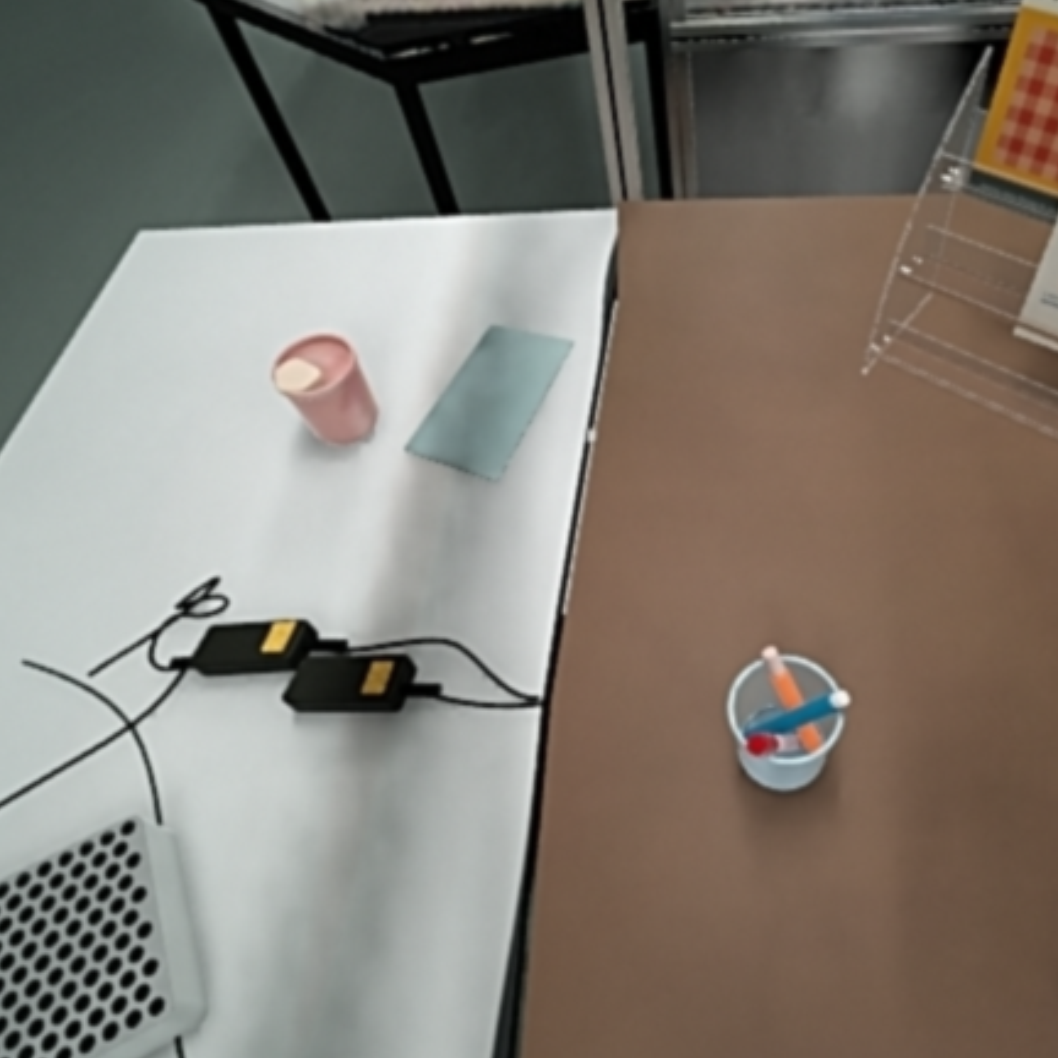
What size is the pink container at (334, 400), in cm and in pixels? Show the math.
Physical size: about 12.9 cm
Edge pixels: (301, 340), (352, 442)
Size in the image = sqrt((352 - 301)^2 + (442 - 340)^2) = 114 px
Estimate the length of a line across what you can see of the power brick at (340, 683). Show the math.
Physical size: about 11.2 cm
Edge pixels: (288, 683), (401, 683)
Size in the image = 401 - 288 = 113 px
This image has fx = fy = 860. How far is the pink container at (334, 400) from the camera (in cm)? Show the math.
Depth = focal length * physical size / size in the image = 860 * 12.9 / 114 = 97.3 cm
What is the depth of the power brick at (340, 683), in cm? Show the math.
Depth = focal length * physical size / size in the image = 860 * 11.2 / 113 = 85.2 cm
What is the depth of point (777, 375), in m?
1.026
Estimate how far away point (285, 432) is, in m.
1.054
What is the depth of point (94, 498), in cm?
102.5
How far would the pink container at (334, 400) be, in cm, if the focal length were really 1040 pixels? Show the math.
Depth = focal length * physical size / size in the image = 1040 * 12.9 / 114 = 117.7 cm
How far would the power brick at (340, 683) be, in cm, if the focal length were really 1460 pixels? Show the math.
Depth = focal length * physical size / size in the image = 1460 * 11.2 / 113 = 144.7 cm
